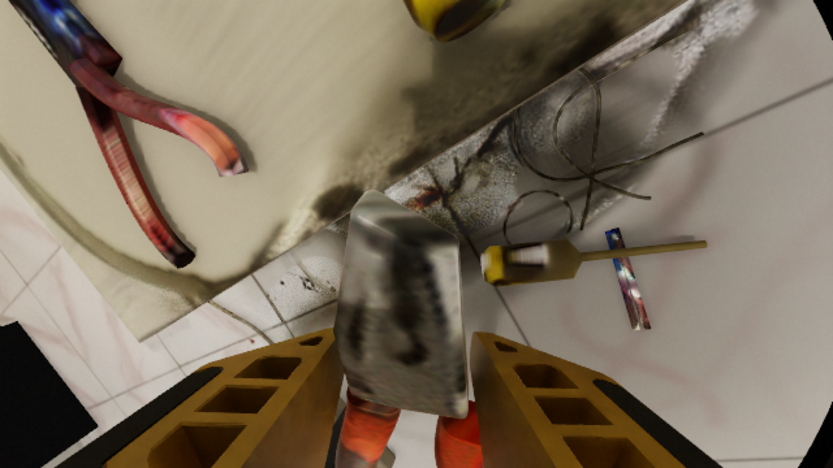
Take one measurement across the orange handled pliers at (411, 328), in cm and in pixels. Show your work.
Real span: about 3.5 cm
Edges: (333, 330), (464, 328)
Span in pixels = sqrt((464 - 333)^2 + (330 - 328)^2) = 131 px
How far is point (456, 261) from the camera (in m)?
0.061
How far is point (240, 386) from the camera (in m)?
0.060
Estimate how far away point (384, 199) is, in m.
0.063
